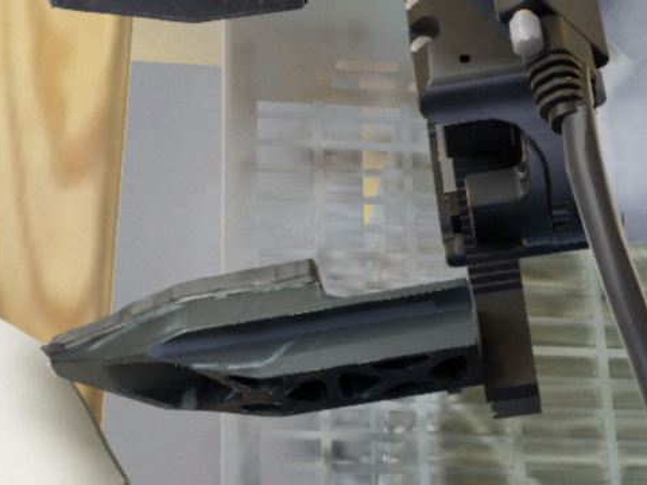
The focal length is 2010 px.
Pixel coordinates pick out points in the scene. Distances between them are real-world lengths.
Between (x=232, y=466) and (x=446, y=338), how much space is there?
1.120 ft

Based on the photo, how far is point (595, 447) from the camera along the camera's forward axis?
0.86m

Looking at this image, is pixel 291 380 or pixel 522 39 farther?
pixel 291 380

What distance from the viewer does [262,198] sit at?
2.970 ft

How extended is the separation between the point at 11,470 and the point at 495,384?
97mm

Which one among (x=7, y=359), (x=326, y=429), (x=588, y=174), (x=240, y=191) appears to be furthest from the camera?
(x=326, y=429)

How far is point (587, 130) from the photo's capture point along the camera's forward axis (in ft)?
0.97

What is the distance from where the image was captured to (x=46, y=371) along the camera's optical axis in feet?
1.35

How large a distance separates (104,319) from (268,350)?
3.2cm

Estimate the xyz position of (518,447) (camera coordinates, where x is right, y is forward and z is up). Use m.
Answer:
(0.083, 0.855, -0.087)

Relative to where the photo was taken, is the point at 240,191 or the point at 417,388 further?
the point at 240,191

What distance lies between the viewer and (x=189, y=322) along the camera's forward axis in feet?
1.16

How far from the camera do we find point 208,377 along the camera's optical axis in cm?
36.8

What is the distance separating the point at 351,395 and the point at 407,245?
1.779 feet

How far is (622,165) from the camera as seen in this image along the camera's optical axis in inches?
14.05

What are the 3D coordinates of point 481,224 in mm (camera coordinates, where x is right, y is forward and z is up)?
(29, 369, 3)

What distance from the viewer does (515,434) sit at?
0.86m
